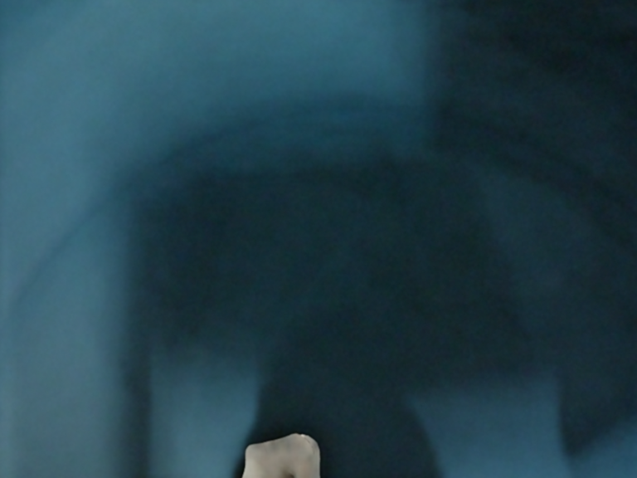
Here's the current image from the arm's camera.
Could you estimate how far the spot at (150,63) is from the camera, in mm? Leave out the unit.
106
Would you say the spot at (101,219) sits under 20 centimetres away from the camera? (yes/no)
yes
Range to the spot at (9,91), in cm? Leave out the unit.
10.2
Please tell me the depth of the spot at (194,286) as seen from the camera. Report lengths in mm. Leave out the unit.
109
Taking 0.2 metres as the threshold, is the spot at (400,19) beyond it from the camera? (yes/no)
no
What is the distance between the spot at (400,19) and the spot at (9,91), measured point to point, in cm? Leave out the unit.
5.5
